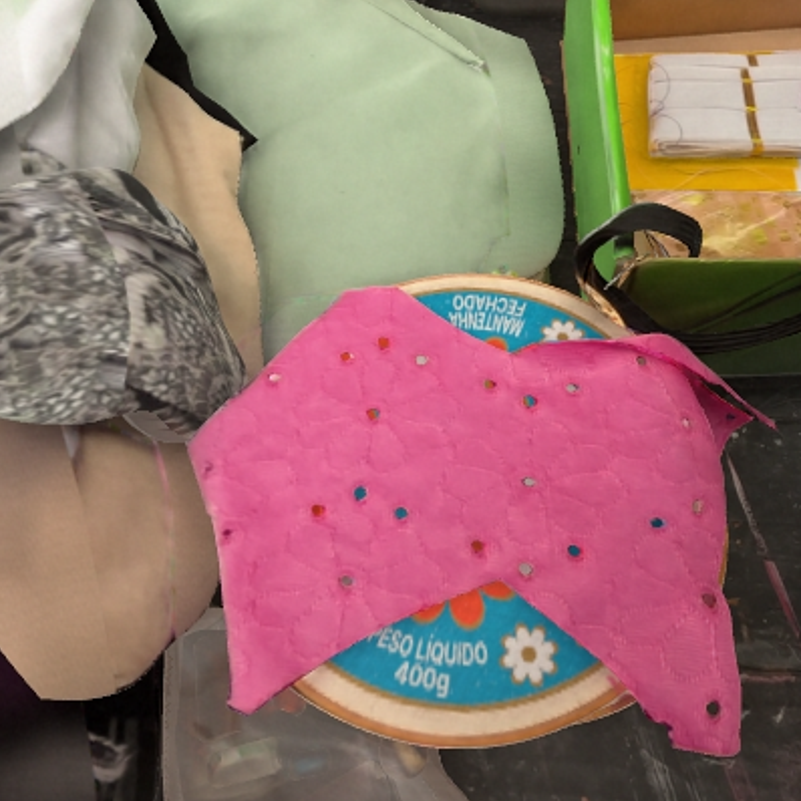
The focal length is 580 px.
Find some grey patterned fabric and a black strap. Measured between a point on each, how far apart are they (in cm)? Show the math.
Grey patterned fabric: pixel (91, 302), depth ≈ 16.5 cm
Black strap: pixel (618, 312), depth ≈ 17.6 cm
Offset in the image plane ≈ 15.4 cm
Depth offset = 17.6 − 16.5 = 1.1 cm
Total distance = √(offset in the image plane² + depth offset²) = √(15.4² + 1.1²) = 15.4 cm
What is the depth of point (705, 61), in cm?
29.2
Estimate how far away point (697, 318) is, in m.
0.206
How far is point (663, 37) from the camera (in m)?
0.314
